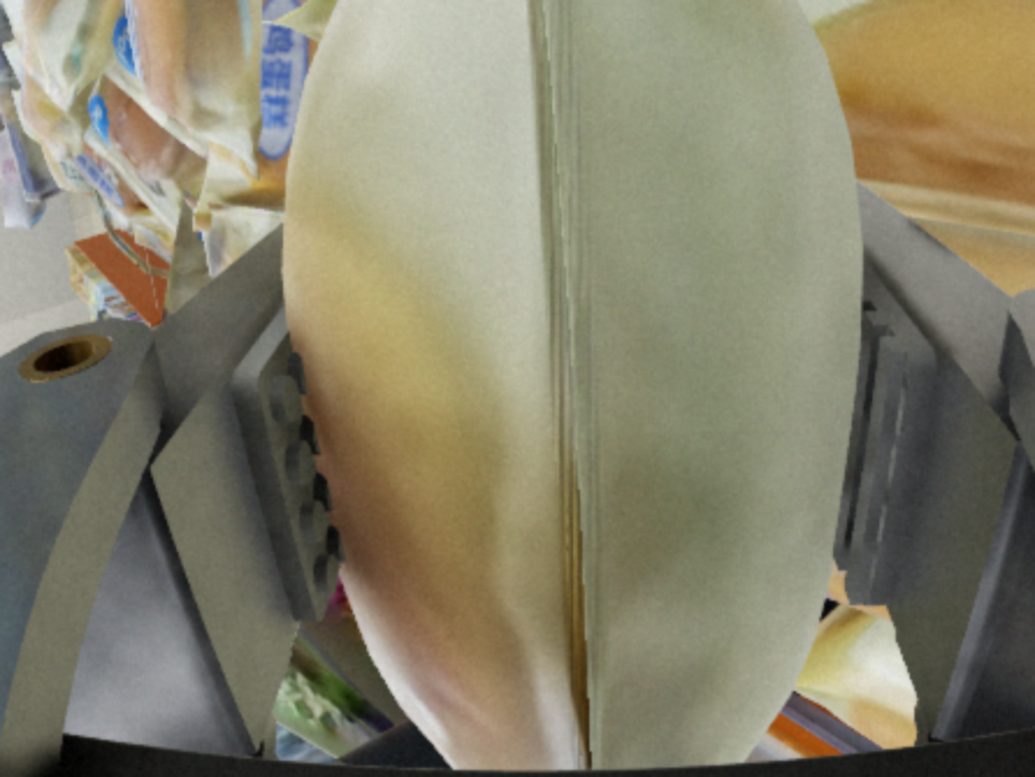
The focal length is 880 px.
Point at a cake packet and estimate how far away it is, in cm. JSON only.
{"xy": [590, 448], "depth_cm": 3.8}
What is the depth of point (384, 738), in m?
0.51
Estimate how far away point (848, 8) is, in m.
0.15
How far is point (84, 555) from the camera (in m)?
0.03
